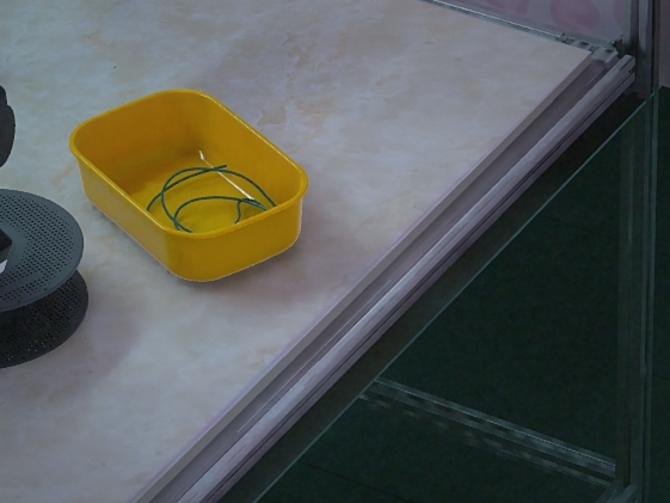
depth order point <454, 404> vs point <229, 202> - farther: point <454, 404>
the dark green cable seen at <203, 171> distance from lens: 11.5 feet
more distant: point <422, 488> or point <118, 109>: point <422, 488>
